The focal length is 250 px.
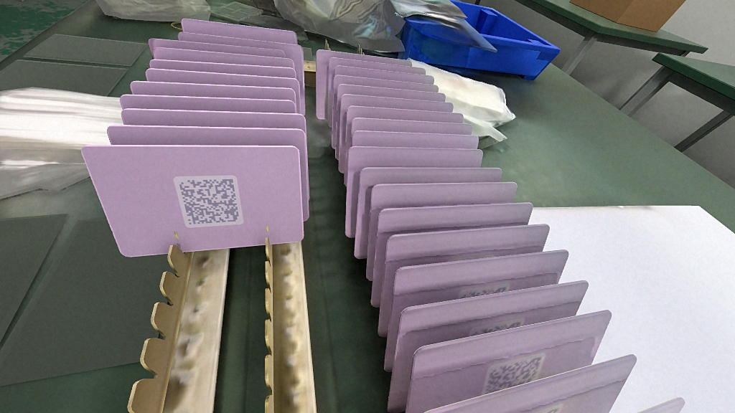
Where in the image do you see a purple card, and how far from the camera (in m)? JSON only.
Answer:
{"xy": [222, 194], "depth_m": 0.123}

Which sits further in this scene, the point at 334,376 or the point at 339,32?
the point at 339,32

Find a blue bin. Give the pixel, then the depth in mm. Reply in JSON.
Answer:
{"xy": [497, 34], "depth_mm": 577}

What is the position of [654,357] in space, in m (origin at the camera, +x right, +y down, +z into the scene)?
(0.182, 0.096, 0.161)

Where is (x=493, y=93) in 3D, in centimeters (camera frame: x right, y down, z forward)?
(18.4, -16.5, 37.1)

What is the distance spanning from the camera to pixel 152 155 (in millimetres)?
109

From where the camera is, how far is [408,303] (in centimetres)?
10.0

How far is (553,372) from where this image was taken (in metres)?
0.102

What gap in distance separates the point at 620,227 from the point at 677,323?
0.271 feet

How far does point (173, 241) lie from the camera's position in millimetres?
126

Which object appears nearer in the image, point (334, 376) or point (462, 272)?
point (462, 272)

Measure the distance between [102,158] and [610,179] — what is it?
1.546 feet

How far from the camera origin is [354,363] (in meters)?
0.143

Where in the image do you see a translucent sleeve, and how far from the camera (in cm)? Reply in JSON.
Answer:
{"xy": [51, 46], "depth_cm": 27.8}

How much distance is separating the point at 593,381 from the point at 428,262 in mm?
66

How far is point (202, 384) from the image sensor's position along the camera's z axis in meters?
0.111

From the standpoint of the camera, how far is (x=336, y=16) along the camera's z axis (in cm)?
40.8

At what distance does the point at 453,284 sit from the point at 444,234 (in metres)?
0.021

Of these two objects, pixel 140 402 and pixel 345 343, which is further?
pixel 345 343

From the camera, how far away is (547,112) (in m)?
0.423

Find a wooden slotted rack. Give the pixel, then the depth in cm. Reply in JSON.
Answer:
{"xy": [176, 365], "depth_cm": 11.3}
